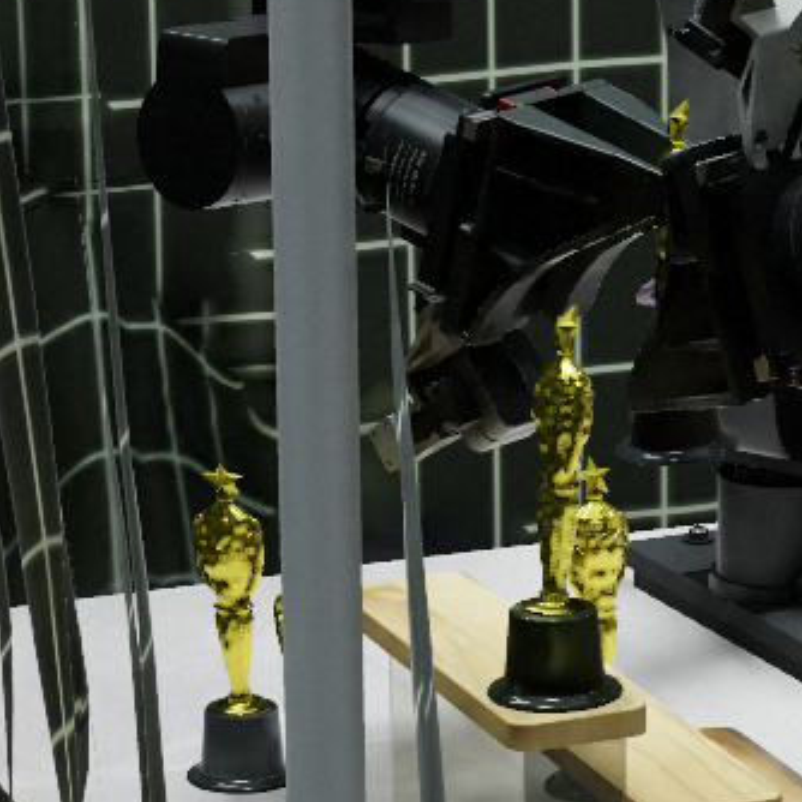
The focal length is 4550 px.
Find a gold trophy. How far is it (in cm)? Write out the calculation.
Location: (675, 426)
Opposite edges: (629, 437), (736, 437)
Size in the image = 736 - 629 = 107 px
True size: about 4.4 cm
Depth = focal length * true size / size in the image = 4550 * 4.4 / 107 = 187.1 cm
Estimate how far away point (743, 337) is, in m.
1.758
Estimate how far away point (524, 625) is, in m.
1.652
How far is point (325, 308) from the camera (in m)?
1.090
